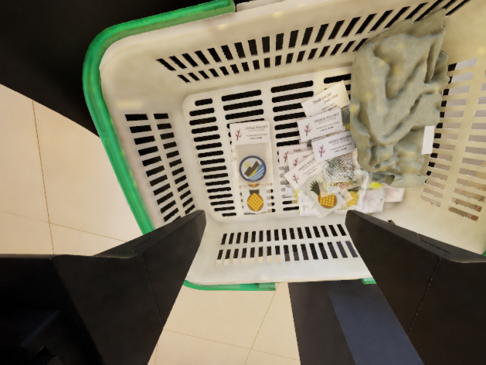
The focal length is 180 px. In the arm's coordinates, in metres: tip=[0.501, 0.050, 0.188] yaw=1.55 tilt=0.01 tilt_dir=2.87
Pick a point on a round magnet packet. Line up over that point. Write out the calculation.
Round magnet packet: pixel (253, 167)
Going straight down, the gripper lands at: (266, 160)
Gap right in the picture ≈ -0.023 m
Gap up in the picture ≈ -0.011 m
Picture right, in the arm's axes = (cos(yaw), sin(yaw)) = (cos(1.55), sin(1.55)) = (0.021, 1.000)
Picture up, in the arm's axes = (-sin(yaw), cos(yaw)) = (-1.000, 0.021)
Move = gap right × picture right + gap up × picture up = -0.023 × (0.021, 1.000) + (-0.011) × (-1.000, 0.021) = (0.011, -0.023) m
Target = tip + move = (0.501, 0.050) + (0.011, -0.023) = (0.512, 0.027) m
Distance to move = √(0.011² + (-0.023)²) = 0.025 m
Lined up before moving (within 0.02 m)? 0.025 ≥ 0.02, so no
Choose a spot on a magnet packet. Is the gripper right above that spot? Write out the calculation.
Magnet packet: pixel (357, 206)
Going straight down, the gripper lands at: (266, 160)
Gap right in the picture ≈ 0.152 m
Gap up in the picture ≈ -0.079 m
Picture right, in the arm's axes = (cos(yaw), sin(yaw)) = (cos(1.55), sin(1.55)) = (0.021, 1.000)
Picture up, in the arm's axes = (-sin(yaw), cos(yaw)) = (-1.000, 0.021)
Move = gap right × picture right + gap up × picture up = 0.152 × (0.021, 1.000) + (-0.079) × (-1.000, 0.021) = (0.082, 0.150) m
Target = tip + move = (0.501, 0.050) + (0.082, 0.150) = (0.583, 0.200) m
Distance to move = √(0.082² + 0.150²) = 0.171 m
Lined up (within 0.02 m)? 0.171 ≥ 0.02, so no
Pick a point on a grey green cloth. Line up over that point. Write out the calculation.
Grey green cloth: pixel (393, 90)
Going straight down, the gripper lands at: (266, 160)
Gap right in the picture ≈ 0.146 m
Gap up in the picture ≈ 0.089 m
Picture right, in the arm's axes = (cos(yaw), sin(yaw)) = (cos(1.55), sin(1.55)) = (0.021, 1.000)
Picture up, in the arm's axes = (-sin(yaw), cos(yaw)) = (-1.000, 0.021)
Move = gap right × picture right + gap up × picture up = 0.146 × (0.021, 1.000) + 0.089 × (-1.000, 0.021) = (-0.086, 0.148) m
Target = tip + move = (0.501, 0.050) + (-0.086, 0.148) = (0.415, 0.198) m
Distance to move = √((-0.086)² + 0.148²) = 0.171 m
Lined up before moving (within 0.02 m)? 0.171 ≥ 0.02, so no
